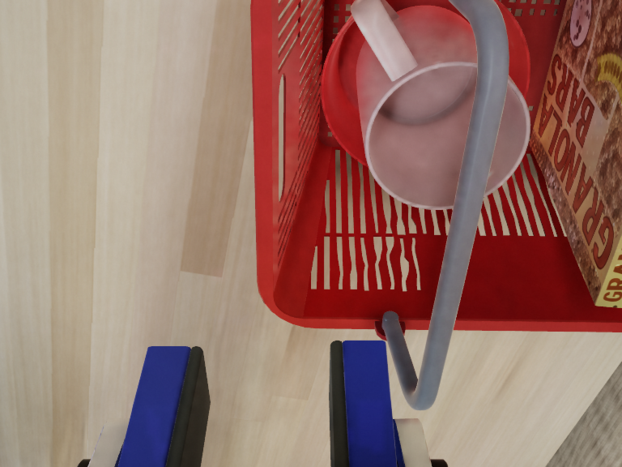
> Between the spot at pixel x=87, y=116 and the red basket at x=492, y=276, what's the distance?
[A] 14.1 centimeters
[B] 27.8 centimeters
B
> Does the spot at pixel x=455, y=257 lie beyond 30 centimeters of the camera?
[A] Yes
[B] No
B
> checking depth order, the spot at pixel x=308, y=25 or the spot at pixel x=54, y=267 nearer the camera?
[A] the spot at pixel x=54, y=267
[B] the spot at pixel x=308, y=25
B
